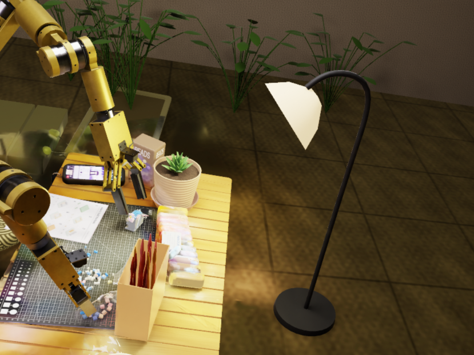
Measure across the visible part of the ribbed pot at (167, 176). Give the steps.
Actual span ≈ 11.5 cm
Edge pixels: (154, 179), (198, 179)
Apparent span = 198 - 154 = 44 px
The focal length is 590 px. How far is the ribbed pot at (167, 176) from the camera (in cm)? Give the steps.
Depth = focal length × actual span / apparent span = 590 × 11.5 / 44 = 154.2 cm
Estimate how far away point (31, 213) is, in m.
0.846
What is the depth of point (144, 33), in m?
2.252
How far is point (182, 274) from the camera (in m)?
1.337
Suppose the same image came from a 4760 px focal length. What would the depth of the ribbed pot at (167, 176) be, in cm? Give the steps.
Depth = focal length × actual span / apparent span = 4760 × 11.5 / 44 = 1244.1 cm
